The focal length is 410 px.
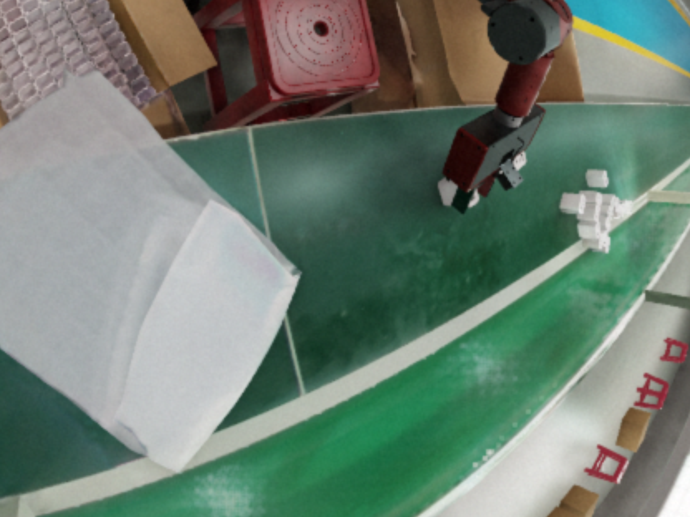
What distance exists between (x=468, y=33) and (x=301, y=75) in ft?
1.258

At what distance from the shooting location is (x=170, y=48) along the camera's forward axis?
2.290 feet

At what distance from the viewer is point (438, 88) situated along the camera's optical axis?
3.368ft

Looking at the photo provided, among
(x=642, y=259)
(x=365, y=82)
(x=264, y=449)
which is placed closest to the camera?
(x=264, y=449)

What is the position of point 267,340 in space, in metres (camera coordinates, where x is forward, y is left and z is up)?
(0.462, 0.088, -0.095)

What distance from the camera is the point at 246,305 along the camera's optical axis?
0.439 metres

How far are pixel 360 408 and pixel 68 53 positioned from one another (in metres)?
0.929

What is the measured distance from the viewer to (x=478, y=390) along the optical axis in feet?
2.553

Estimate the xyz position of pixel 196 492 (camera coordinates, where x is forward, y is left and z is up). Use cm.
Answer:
(47.0, 19.7, -32.1)

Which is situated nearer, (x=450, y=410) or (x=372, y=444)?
(x=372, y=444)

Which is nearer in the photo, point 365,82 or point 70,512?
point 70,512

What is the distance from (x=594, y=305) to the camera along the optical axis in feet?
3.568

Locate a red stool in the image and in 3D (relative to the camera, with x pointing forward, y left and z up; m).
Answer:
[284,32], at (0.744, 0.125, 0.460)

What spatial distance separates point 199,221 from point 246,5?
60.3 centimetres

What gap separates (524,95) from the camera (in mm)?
409

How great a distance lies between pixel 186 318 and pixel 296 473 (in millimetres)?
312

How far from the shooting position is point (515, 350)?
0.834 metres

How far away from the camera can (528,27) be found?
29.2cm
